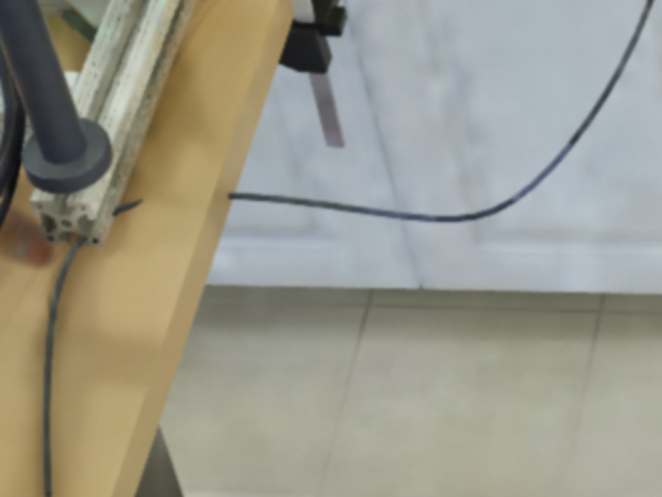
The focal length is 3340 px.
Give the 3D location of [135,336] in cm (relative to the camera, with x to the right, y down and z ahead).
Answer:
(-11.3, 5.1, 195.2)

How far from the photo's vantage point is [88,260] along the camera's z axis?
2.001 meters

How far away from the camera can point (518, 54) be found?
2.755 m

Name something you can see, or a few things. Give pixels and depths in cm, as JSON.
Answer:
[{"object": "thick cord", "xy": [8, 139], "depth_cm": 200.6}]

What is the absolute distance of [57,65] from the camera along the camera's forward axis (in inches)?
76.40

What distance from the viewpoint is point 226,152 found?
6.702ft

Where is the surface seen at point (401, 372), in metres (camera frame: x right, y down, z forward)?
(0.065, 0.114, 3.076)

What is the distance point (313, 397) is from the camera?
307.7cm

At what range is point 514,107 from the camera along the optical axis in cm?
280.3

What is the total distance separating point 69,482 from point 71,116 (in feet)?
0.734

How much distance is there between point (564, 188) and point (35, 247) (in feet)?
3.056

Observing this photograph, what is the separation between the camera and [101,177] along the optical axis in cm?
198.9

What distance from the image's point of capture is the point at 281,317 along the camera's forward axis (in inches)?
124.09
